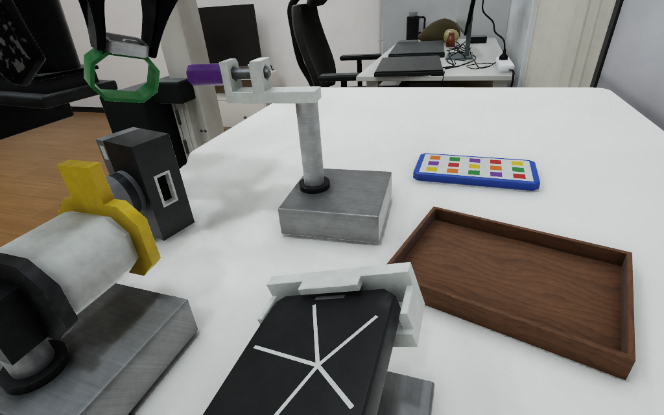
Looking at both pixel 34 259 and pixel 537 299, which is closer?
pixel 34 259

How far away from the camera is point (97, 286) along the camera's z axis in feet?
0.594

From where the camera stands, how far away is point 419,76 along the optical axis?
1477mm

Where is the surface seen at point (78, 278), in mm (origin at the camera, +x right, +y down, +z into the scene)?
(-116, 33, 172)

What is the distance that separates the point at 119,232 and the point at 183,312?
0.058 metres

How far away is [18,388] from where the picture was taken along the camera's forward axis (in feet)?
0.550

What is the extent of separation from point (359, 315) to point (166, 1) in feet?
1.036

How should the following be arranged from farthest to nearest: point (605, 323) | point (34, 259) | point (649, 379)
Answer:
1. point (605, 323)
2. point (649, 379)
3. point (34, 259)

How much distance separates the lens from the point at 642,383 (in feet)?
0.606

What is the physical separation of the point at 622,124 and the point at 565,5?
3.043ft

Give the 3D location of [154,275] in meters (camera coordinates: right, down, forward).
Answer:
(-0.135, 0.052, 0.284)

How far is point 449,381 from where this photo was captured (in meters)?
0.192

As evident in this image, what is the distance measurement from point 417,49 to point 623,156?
170.4cm

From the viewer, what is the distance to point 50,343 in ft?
0.621

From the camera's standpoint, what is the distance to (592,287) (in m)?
0.237

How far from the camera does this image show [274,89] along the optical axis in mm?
300

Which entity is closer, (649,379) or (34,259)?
(34,259)
